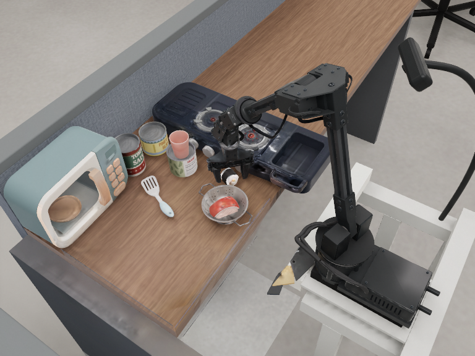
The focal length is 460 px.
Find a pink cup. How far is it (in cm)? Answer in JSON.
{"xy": [180, 136], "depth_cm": 101.7}
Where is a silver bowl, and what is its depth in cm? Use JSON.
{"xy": [229, 218], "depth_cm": 95.5}
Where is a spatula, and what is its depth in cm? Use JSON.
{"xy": [156, 193], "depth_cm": 101.2}
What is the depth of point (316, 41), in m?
1.393
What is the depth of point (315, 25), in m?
1.452
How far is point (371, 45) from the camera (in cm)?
137.2
